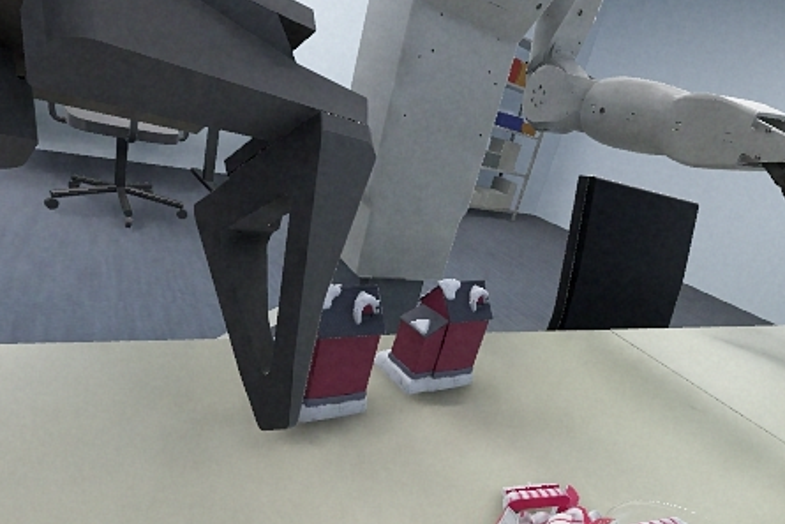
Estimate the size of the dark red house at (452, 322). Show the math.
Physical size ≈ 13.7 cm
Endpoints: (407, 394), (479, 280)
Size in pixels = √((479 − 407)² + (394 − 280)²) = 135 px
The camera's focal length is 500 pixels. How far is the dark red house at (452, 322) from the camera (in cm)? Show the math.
Depth = focal length × physical size / size in pixels = 500 × 13.7 / 135 = 50.7 cm
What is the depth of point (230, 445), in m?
0.365
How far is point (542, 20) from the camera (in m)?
0.866
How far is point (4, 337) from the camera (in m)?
1.503
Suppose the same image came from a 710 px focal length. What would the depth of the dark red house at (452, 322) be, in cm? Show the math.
Depth = focal length × physical size / size in pixels = 710 × 13.7 / 135 = 72.1 cm
